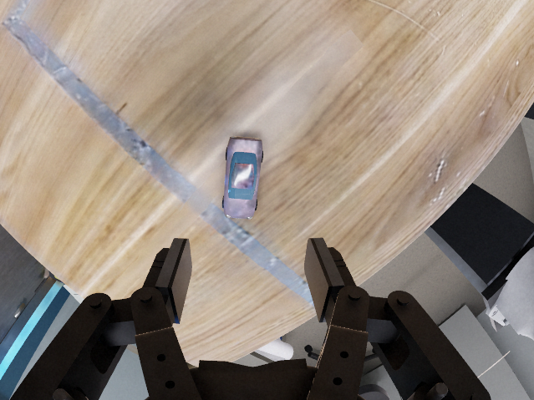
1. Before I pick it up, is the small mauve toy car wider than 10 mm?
Yes
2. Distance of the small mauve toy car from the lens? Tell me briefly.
224 mm, roughly.
